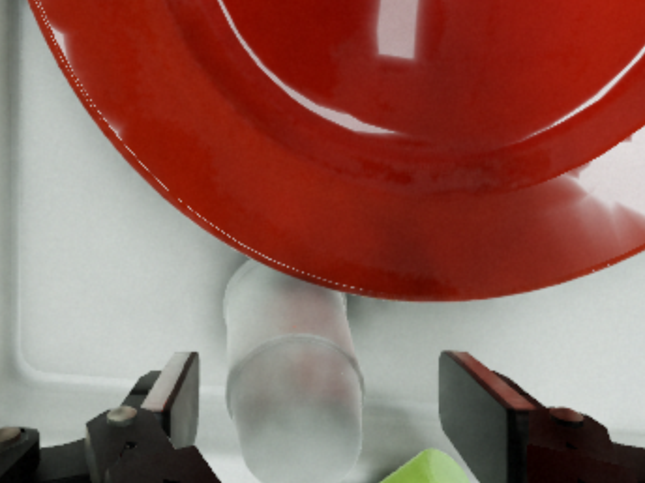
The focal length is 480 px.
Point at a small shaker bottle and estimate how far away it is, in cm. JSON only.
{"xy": [265, 311], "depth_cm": 13.9}
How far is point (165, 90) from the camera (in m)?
0.143
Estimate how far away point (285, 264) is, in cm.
14.9
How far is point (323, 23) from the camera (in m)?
0.153
